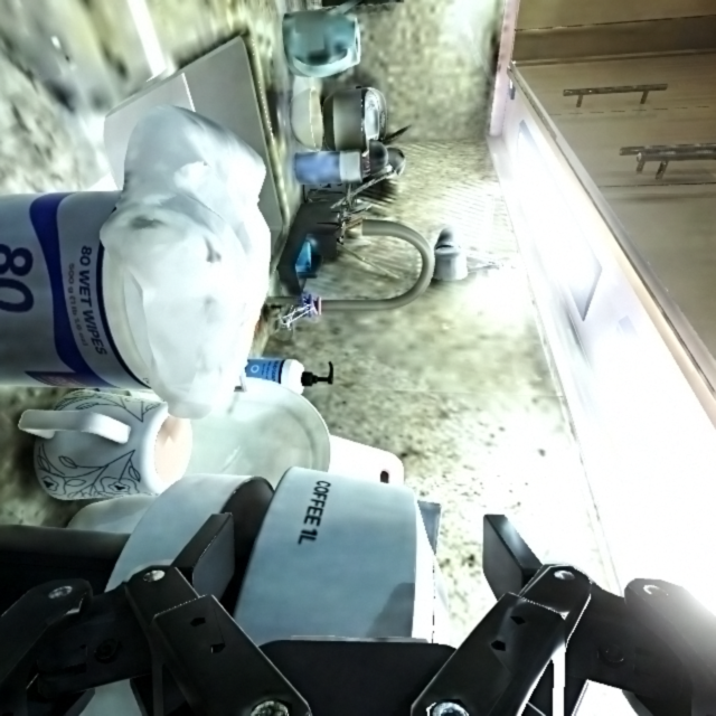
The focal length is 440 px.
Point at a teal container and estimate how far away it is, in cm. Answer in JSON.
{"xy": [327, 43], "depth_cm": 100.3}
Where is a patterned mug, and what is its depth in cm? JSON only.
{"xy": [67, 460], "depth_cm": 36.3}
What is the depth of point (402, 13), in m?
1.477
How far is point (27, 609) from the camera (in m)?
0.093
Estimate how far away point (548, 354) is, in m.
0.848
